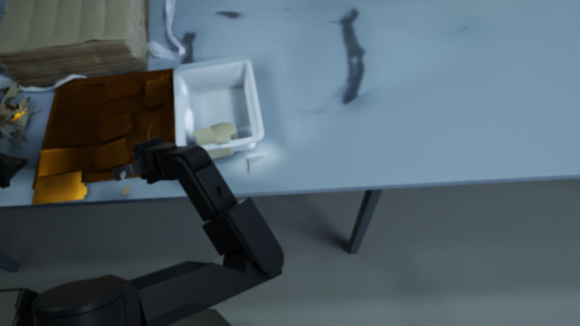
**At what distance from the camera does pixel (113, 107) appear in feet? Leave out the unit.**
4.1

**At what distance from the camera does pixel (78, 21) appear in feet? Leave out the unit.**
4.2

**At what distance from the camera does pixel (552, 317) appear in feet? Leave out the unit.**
5.3

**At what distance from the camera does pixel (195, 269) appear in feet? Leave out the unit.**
2.4

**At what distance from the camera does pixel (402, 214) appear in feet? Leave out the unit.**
6.1

